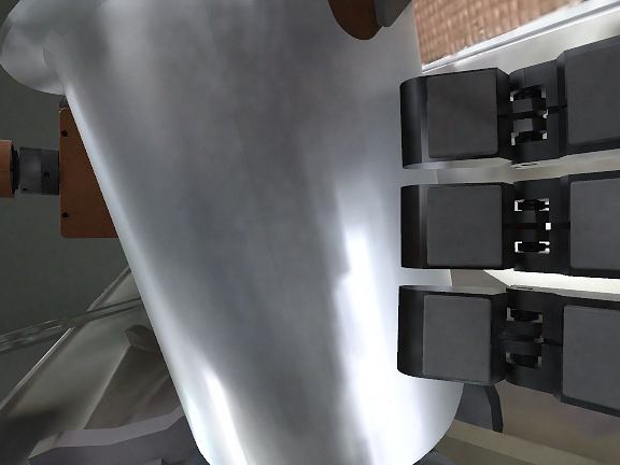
point x=130, y=363-point x=571, y=386 closer to camera: point x=571, y=386
viewer distance to point x=120, y=423 (cm): 30.4
further back: point x=89, y=183 or point x=404, y=287: point x=89, y=183
point x=503, y=127 z-depth (cm): 12.8
true distance point x=130, y=363 to point x=120, y=423 (cm): 9.2
depth reading for point x=160, y=98 (cm): 12.7
